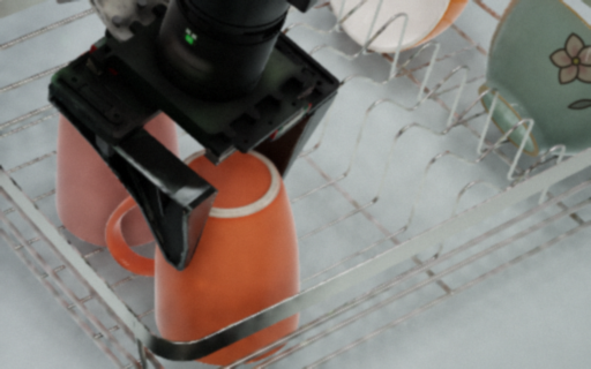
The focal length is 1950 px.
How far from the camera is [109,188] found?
1.14 meters

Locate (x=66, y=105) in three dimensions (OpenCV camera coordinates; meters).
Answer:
(-0.118, -0.041, 1.004)

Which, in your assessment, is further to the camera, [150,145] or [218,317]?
[218,317]

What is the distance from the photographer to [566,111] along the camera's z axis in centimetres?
118.9

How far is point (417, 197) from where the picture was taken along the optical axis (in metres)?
1.17

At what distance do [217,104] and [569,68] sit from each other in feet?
0.90

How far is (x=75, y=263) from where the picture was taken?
105.2 cm

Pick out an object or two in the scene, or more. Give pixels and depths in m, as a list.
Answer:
- silver wire dish rack [34,219]: 1.078 m

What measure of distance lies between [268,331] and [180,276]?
0.06m

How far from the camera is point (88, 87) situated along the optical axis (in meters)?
1.01

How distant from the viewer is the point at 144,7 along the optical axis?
3.379 ft

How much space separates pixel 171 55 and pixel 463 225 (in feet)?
0.68

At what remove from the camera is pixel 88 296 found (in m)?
1.14

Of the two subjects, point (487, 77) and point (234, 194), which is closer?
point (234, 194)

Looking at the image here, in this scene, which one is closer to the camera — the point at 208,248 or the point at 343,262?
the point at 208,248

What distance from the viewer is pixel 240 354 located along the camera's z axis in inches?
42.89

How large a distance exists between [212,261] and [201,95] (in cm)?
10.2

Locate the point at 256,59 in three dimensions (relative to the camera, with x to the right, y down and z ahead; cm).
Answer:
(-1.9, -6.3, 98.2)
